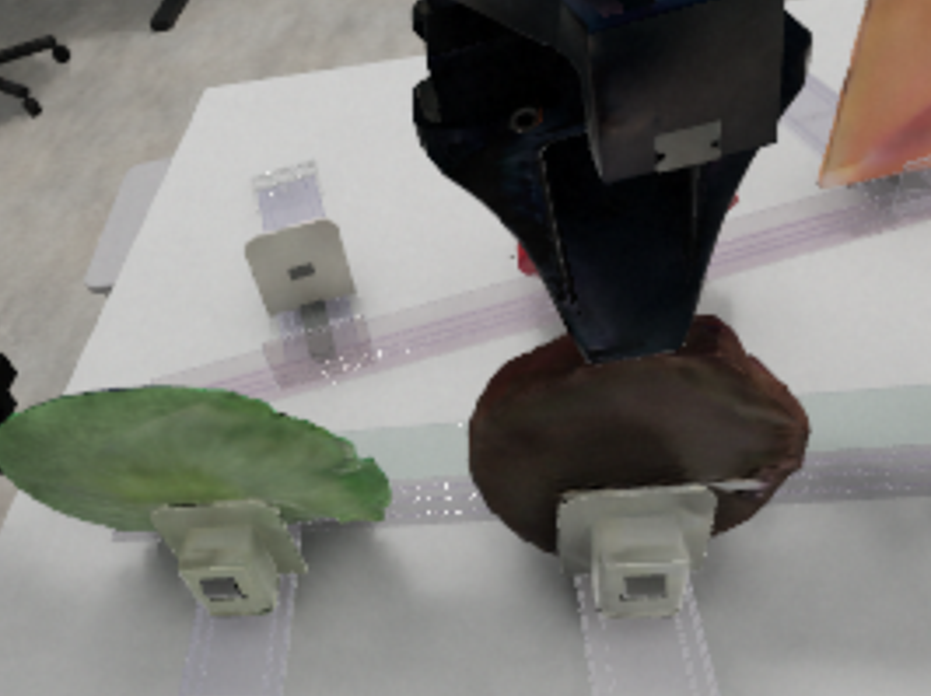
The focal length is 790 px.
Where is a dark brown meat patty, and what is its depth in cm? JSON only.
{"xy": [544, 403], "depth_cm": 20.0}
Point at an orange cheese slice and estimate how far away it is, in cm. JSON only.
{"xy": [904, 99], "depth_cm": 31.0}
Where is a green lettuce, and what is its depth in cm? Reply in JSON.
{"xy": [134, 459], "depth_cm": 21.9}
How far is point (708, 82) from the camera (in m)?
0.086
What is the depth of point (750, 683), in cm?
22.1
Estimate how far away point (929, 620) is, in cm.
22.3
